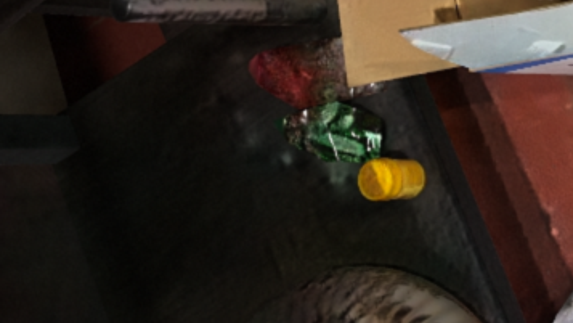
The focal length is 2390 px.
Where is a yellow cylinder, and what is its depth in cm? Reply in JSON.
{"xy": [376, 177], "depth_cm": 255.9}
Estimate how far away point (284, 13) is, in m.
2.620
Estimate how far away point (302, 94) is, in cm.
263.0
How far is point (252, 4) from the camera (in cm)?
258.5
